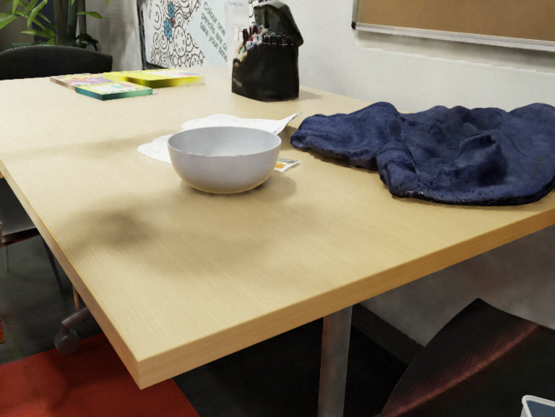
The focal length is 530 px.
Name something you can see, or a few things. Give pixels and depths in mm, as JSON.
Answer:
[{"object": "grey bowl", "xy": [207, 160], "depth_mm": 722}, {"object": "navy blue cloth", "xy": [480, 170], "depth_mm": 756}]

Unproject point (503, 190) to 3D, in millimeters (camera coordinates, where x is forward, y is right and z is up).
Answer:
(734, 312, 25)

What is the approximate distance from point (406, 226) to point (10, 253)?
6.475 feet

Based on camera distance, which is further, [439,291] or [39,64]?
[39,64]

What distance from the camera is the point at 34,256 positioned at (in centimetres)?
216.8

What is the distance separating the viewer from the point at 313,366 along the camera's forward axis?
5.118 feet

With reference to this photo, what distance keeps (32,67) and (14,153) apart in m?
1.115

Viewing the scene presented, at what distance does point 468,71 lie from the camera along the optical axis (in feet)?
3.965

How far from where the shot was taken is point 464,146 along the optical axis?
31.20 inches

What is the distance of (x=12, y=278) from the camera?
2.004m

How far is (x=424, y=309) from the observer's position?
147.3 centimetres

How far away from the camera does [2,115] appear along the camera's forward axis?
3.957ft

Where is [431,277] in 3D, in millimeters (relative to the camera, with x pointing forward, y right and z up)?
(1430, 413, -185)

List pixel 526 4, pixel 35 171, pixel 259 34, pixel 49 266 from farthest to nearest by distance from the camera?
pixel 49 266, pixel 259 34, pixel 526 4, pixel 35 171

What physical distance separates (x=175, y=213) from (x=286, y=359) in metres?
1.000

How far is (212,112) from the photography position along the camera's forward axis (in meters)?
1.276

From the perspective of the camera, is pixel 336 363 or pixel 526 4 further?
pixel 526 4

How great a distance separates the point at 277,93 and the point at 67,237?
870 millimetres
